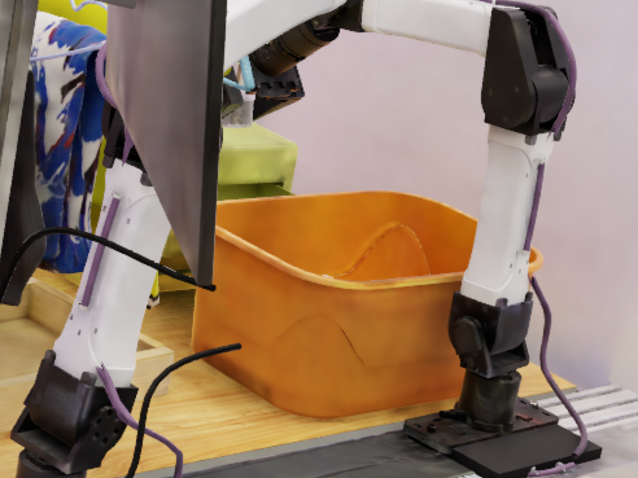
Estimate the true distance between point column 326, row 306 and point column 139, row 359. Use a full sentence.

The direct distance between point column 326, row 306 and point column 139, row 359 works out to 0.21 m.

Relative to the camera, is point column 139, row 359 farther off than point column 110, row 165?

yes

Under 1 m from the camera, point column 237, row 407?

no

